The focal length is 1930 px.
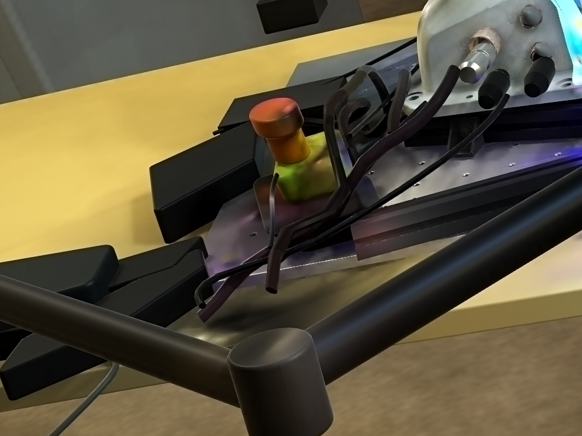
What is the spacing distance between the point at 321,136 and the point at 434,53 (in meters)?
0.11

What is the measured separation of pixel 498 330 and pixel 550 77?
5.073 ft

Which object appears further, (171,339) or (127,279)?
(127,279)

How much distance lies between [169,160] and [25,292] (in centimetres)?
70.1

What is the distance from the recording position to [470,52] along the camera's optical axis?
1490 millimetres

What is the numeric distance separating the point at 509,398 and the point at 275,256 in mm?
1492

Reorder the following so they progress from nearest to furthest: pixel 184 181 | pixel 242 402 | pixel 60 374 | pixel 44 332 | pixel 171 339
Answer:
pixel 242 402 → pixel 171 339 → pixel 44 332 → pixel 60 374 → pixel 184 181

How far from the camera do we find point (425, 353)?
2972mm

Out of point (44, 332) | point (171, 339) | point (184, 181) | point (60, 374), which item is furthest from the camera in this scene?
point (184, 181)

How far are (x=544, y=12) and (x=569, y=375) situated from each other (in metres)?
1.37

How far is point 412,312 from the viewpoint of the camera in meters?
0.81

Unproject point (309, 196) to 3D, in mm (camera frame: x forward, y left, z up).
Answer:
(1456, -14, 16)

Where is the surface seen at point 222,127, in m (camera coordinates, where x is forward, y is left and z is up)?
(1.685, 0.060, 0.079)

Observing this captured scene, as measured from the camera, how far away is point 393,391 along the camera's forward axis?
2.89 m

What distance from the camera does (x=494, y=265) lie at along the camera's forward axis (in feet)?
2.72

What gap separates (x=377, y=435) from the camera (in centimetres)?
278.4

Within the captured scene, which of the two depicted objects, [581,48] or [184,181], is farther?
[184,181]

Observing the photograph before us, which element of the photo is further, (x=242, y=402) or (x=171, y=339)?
(x=171, y=339)

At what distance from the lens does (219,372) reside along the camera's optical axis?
31.66 inches

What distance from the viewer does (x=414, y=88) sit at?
61.72 inches

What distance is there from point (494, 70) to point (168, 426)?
1.60m

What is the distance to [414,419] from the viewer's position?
9.167 feet

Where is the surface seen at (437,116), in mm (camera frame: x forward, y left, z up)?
(1521, -116, 80)
